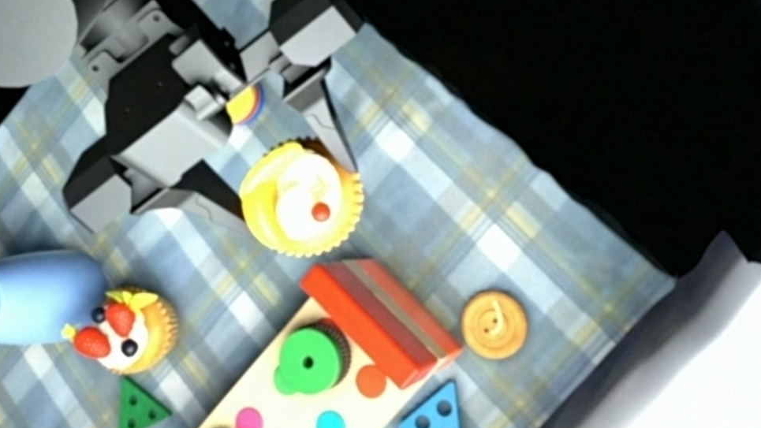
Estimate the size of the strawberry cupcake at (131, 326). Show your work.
True size ≈ 7.0 cm
Edge pixels: (93, 357), (164, 300)
Size in the image = √((164 - 93)² + (357 - 300)²) = 91 px
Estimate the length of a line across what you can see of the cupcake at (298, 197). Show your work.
True size ≈ 6.5 cm
Edge pixels: (258, 161), (345, 238)
Size in the image = √((345 - 258)² + (238 - 161)²) = 116 px
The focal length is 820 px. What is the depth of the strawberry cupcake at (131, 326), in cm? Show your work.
Distance from the camera = focal length × true size / size in the image = 820 × 7.0 / 91 = 63.1 cm
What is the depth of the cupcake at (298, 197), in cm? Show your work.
Distance from the camera = focal length × true size / size in the image = 820 × 6.5 / 116 = 45.9 cm
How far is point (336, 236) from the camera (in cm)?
46.1
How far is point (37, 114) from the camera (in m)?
0.74
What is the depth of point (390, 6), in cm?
145.1
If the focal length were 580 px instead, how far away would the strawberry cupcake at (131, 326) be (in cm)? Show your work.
Distance from the camera = focal length × true size / size in the image = 580 × 7.0 / 91 = 44.6 cm
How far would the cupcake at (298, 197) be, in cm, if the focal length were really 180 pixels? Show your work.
Distance from the camera = focal length × true size / size in the image = 180 × 6.5 / 116 = 10.1 cm
